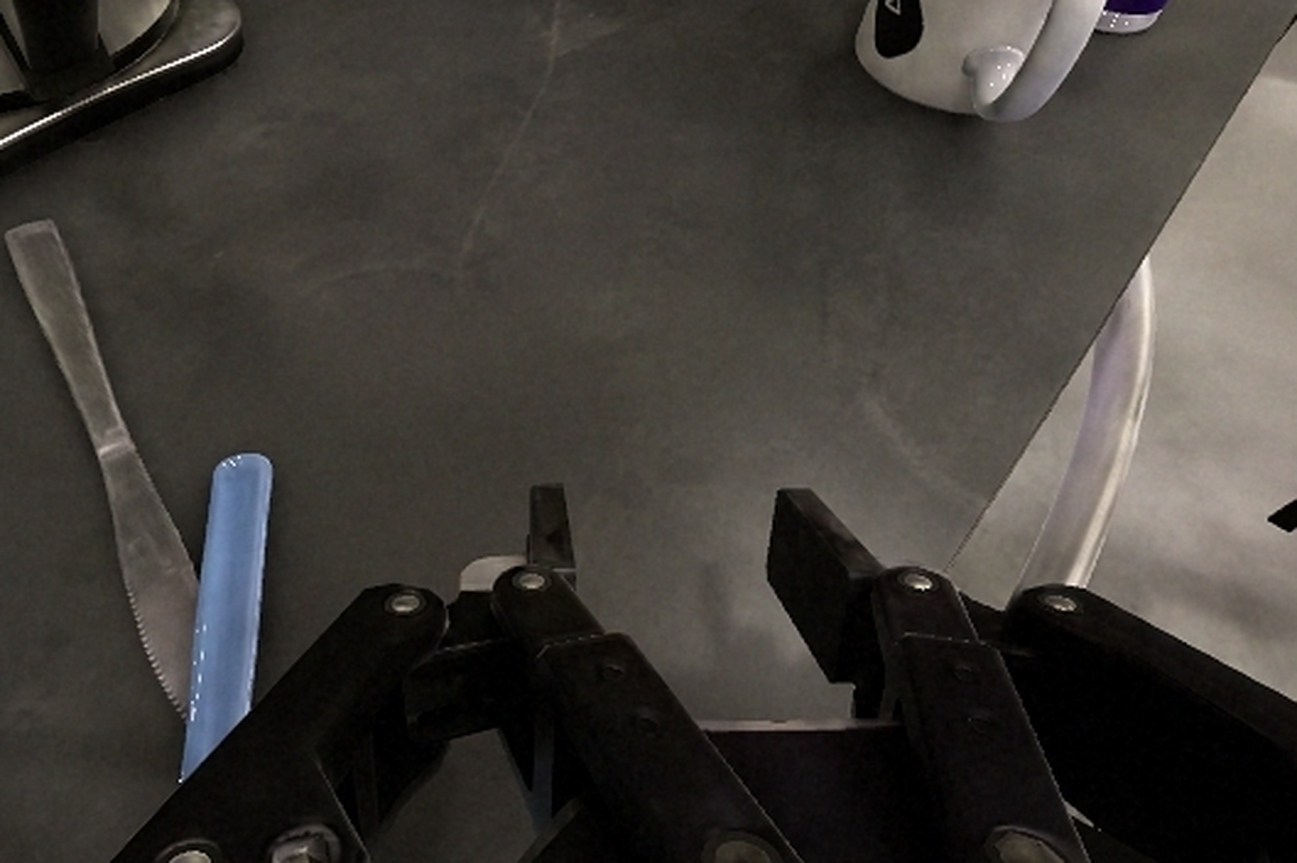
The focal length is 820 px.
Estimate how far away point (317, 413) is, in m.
0.263
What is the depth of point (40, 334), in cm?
27.8
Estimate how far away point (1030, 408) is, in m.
0.272
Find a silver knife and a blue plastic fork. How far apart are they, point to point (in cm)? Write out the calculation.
Silver knife: pixel (160, 594), depth ≈ 22.4 cm
Blue plastic fork: pixel (229, 648), depth ≈ 21.3 cm
Gap in the image plane ≈ 2.6 cm
Depth gap = 22.4 - 21.3 = 1.1 cm
Straight-line distance = √(gap in the image plane² + depth gap²) = √(2.6² + 1.1²) = 2.8 cm
